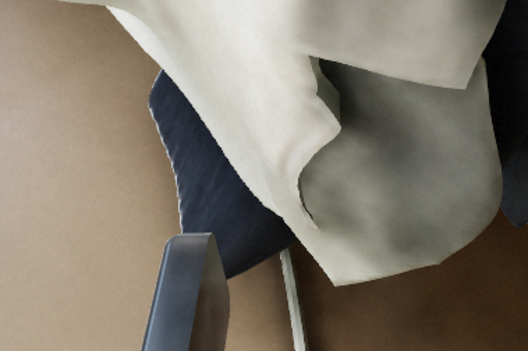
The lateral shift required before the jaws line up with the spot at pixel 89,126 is 12.4cm left.
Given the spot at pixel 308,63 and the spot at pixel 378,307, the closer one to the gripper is the spot at pixel 308,63.
